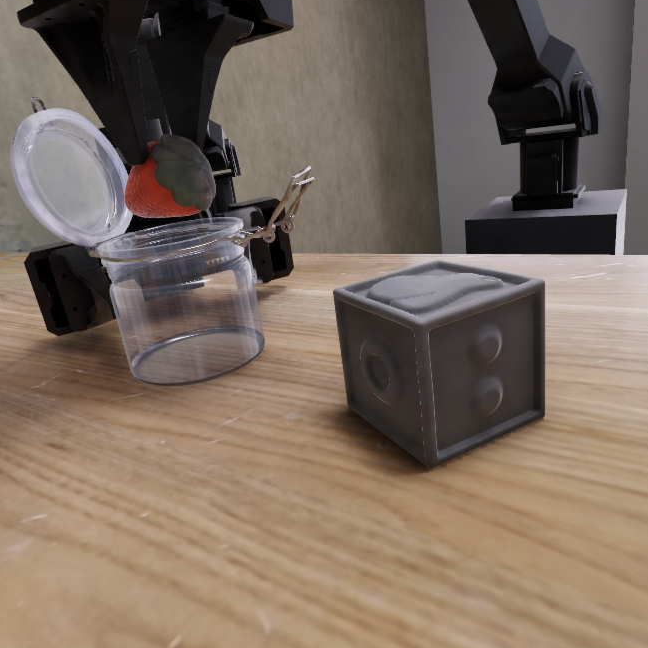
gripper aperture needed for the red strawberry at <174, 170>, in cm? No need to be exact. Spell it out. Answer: Four centimetres.
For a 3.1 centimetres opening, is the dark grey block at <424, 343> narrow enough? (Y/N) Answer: N.
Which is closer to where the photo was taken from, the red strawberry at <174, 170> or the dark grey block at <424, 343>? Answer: The dark grey block.
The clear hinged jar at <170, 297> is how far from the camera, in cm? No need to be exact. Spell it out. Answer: Twenty-five centimetres.
